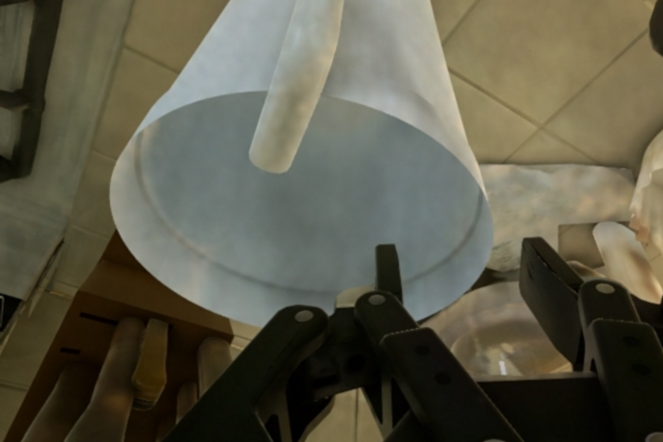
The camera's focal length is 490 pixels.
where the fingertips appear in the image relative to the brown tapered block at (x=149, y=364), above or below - above
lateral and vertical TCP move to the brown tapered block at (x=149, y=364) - 6 inches left, 3 inches down
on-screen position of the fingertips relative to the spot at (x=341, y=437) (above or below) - above
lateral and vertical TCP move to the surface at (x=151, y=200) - 5 inches left, 0 inches up
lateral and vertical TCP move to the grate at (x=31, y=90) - 12 inches left, 2 inches up
